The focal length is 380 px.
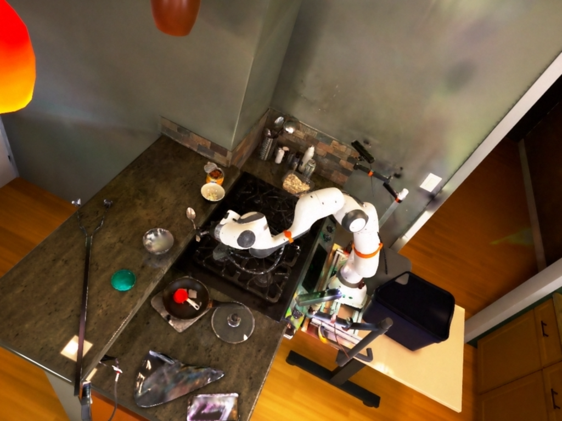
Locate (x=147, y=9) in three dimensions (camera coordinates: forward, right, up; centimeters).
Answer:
(161.2, -57.0, 85.7)

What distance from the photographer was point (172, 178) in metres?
1.874

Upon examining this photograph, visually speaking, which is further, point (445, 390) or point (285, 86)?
point (285, 86)

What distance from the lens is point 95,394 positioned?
138.2 cm

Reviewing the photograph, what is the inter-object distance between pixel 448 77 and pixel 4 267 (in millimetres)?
2855

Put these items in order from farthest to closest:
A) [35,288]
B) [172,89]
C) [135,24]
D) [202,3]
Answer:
[172,89]
[135,24]
[202,3]
[35,288]

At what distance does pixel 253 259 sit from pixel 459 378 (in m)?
1.211

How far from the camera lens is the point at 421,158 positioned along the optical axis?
2.175 m

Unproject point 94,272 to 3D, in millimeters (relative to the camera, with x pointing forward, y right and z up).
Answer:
(1464, -721, -241)

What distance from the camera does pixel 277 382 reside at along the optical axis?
2.463 meters

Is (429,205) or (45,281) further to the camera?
(429,205)

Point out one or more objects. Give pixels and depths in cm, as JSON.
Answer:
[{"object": "frying pan", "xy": [167, 294], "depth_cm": 164.5}, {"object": "shiny crumpled bag", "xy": [167, 373], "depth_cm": 144.2}, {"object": "dark plastic container", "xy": [425, 297], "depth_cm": 189.7}, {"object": "storage tub", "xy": [411, 337], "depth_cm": 187.1}, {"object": "stovetop grate", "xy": [232, 278], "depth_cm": 177.7}]

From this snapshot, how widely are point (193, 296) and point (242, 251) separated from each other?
0.353 metres

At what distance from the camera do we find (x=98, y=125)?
2.198 m

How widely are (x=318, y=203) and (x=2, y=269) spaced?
219.6 centimetres

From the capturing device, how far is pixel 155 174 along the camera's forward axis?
185.7cm

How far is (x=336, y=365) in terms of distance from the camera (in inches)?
104.40

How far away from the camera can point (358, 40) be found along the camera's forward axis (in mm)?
1885
